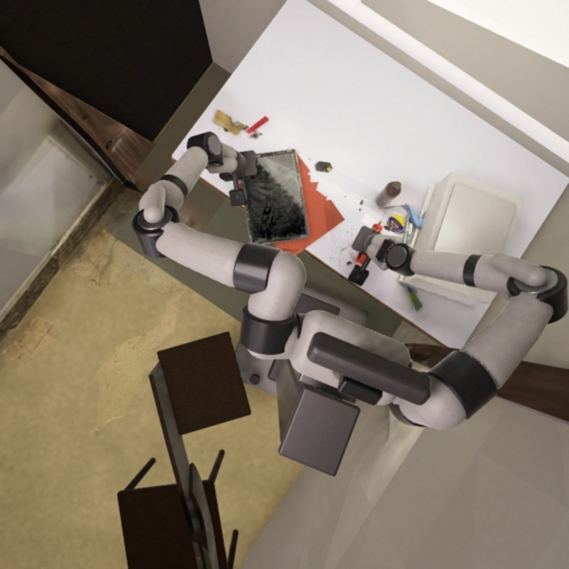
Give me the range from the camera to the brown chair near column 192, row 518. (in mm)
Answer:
~1304 mm
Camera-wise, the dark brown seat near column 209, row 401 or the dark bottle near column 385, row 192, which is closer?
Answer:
The dark bottle
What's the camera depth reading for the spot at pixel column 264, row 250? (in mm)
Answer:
~723 mm
